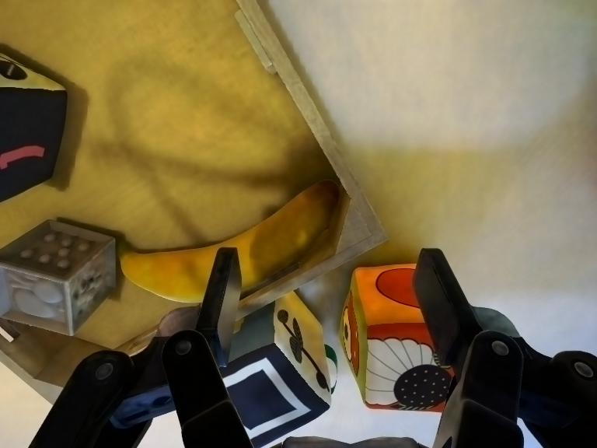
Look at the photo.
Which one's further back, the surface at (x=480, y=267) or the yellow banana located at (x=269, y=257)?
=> The surface at (x=480, y=267).
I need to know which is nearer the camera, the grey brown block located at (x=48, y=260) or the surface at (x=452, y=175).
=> The grey brown block located at (x=48, y=260).
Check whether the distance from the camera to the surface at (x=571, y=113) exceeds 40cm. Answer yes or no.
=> No.
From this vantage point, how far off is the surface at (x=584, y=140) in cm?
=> 24.8cm.
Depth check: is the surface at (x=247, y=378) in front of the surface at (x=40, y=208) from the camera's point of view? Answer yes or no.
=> Yes.
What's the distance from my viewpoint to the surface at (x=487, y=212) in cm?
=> 26.8cm.
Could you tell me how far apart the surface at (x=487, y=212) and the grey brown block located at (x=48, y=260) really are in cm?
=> 32.8cm.
